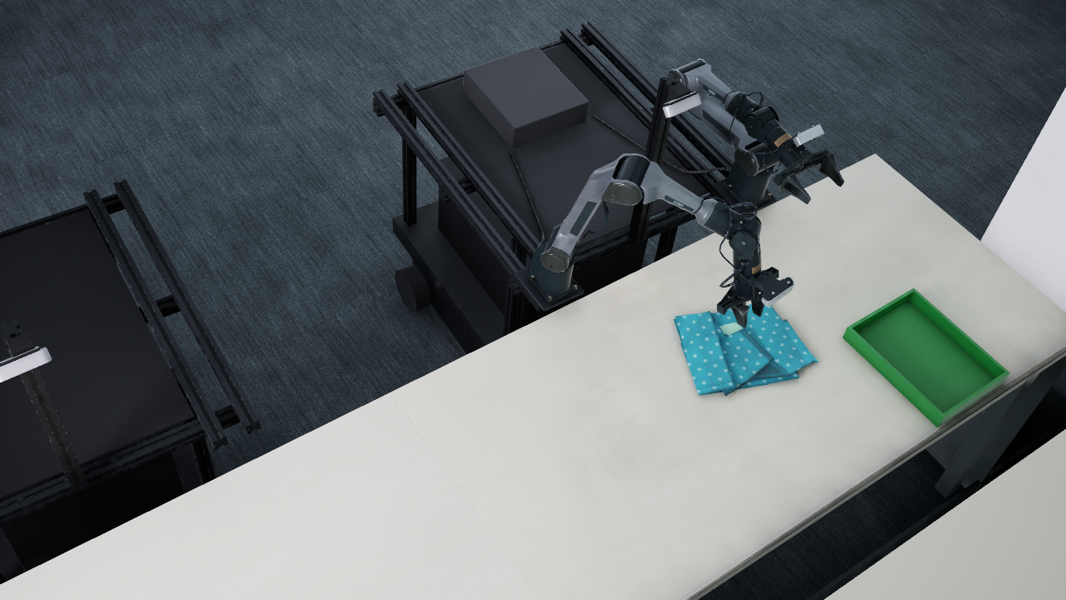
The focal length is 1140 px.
What is the width of the box at (929, 342) (feet)? Round it. Leave out the unit.
1
